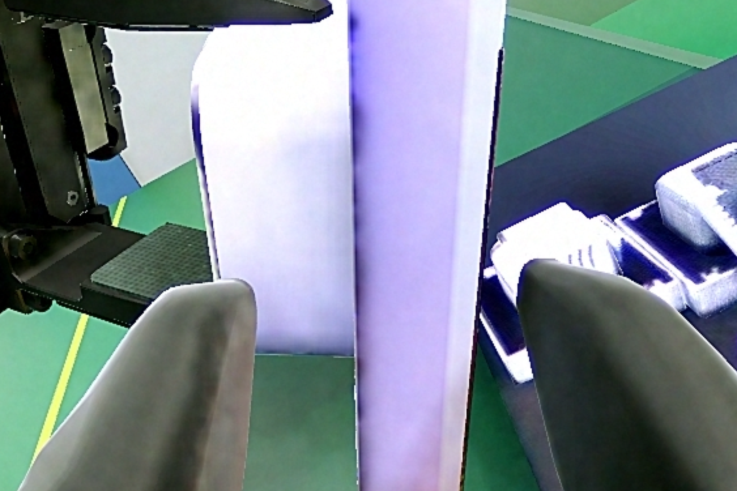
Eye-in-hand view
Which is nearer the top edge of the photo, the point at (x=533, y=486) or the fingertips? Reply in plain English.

The fingertips are nearer the top of the photo than the point at (x=533, y=486).

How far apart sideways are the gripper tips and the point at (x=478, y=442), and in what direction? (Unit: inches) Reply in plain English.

The arm's lateral step to align the jaws with the point at (x=478, y=442) is 2.6 inches to the right.

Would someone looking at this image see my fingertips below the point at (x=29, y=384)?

No.

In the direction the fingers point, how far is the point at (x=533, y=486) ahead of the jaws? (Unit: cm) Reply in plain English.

Measured along the approach axis, the fingertips are short of the point at (x=533, y=486) by 14.1 centimetres.

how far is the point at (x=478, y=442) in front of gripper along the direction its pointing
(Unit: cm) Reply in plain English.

Along where the gripper points, the separation between its tips and the point at (x=478, y=442) is 18.1 centimetres.

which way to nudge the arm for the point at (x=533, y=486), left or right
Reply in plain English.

For alignment with the point at (x=533, y=486), the direction of travel is right.

